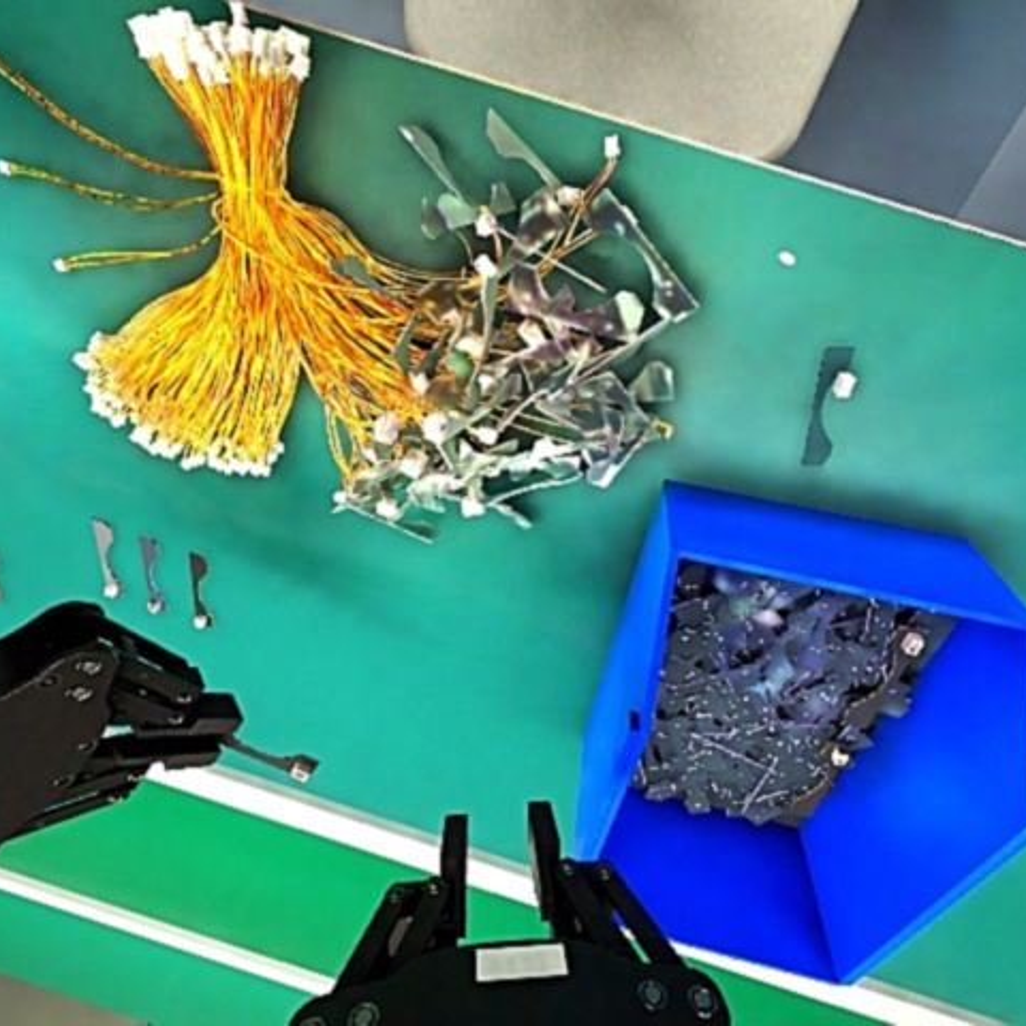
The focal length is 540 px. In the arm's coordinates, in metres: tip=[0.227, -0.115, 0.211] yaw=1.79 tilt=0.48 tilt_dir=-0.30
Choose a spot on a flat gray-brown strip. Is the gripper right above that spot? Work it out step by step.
Flat gray-brown strip: pixel (287, 764)
Going straight down, the gripper lands at: (545, 602)
Gap right in the picture ≈ -0.100 m
Gap up in the picture ≈ -0.038 m
Picture right, in the arm's axes = (cos(yaw), sin(yaw)) = (cos(1.79), sin(1.79)) = (-0.217, 0.976)
Picture up, in the arm's axes = (-sin(yaw), cos(yaw)) = (-0.976, -0.217)
Move = gap right · picture right + gap up · picture up = -0.100 · (-0.217, 0.976) + (-0.038) · (-0.976, -0.217) = (0.059, -0.089) m
Target = tip + move = (0.227, -0.115) + (0.059, -0.089) = (0.286, -0.204) m
Length of the move = √(0.059² + (-0.089)²) = 0.107 m
Lined up (within 0.02 m)? 0.107 ≥ 0.02, so no
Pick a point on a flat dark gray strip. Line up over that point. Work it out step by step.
Flat dark gray strip: pixel (817, 439)
Going straight down, the gripper lands at: (545, 602)
Gap right in the picture ≈ 0.101 m
Gap up in the picture ≈ 0.104 m
Picture right, in the arm's axes = (cos(yaw), sin(yaw)) = (cos(1.79), sin(1.79)) = (-0.217, 0.976)
Picture up, in the arm's axes = (-sin(yaw), cos(yaw)) = (-0.976, -0.217)
Move = gap right · picture right + gap up · picture up = 0.101 · (-0.217, 0.976) + 0.104 · (-0.976, -0.217) = (-0.123, 0.076) m
Target = tip + move = (0.227, -0.115) + (-0.123, 0.076) = (0.104, -0.039) m
Length of the move = √((-0.123)² + 0.076²) = 0.145 m
Already lined up (within 0.02 m)? 0.145 ≥ 0.02, so no
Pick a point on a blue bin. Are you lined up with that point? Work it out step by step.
Blue bin: pixel (721, 774)
Going straight down, the gripper lands at: (545, 602)
Gap right in the picture ≈ 0.098 m
Gap up in the picture ≈ -0.066 m
Picture right, in the arm's axes = (cos(yaw), sin(yaw)) = (cos(1.79), sin(1.79)) = (-0.217, 0.976)
Picture up, in the arm's axes = (-sin(yaw), cos(yaw)) = (-0.976, -0.217)
Move = gap right · picture right + gap up · picture up = 0.098 · (-0.217, 0.976) + (-0.066) · (-0.976, -0.217) = (0.043, 0.110) m
Target = tip + move = (0.227, -0.115) + (0.043, 0.110) = (0.270, -0.005) m
Length of the move = √(0.043² + 0.110²) = 0.118 m
Lined up (within 0.02 m)? 0.118 ≥ 0.02, so no
